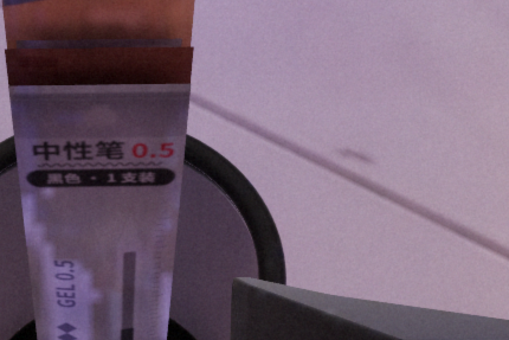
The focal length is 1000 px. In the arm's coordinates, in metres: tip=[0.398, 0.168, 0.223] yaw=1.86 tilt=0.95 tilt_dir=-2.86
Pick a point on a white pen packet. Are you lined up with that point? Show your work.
White pen packet: pixel (78, 244)
Going straight down, the gripper lands: below the picture
Gap right in the picture ≈ 0.000 m
Gap up in the picture ≈ 0.040 m
Picture right, in the arm's axes = (cos(yaw), sin(yaw)) = (cos(1.86), sin(1.86)) = (-0.285, 0.958)
Picture up, in the arm's axes = (-sin(yaw), cos(yaw)) = (-0.958, -0.285)
Move = gap right × picture right + gap up × picture up = 0.000 × (-0.285, 0.958) + 0.040 × (-0.958, -0.285) = (-0.038, -0.011) m
Target = tip + move = (0.398, 0.168) + (-0.038, -0.011) = (0.360, 0.157) m
Length of the move = √((-0.038)² + (-0.011)²) = 0.040 m
Lined up (within 0.02 m)? 0.040 ≥ 0.02, so no
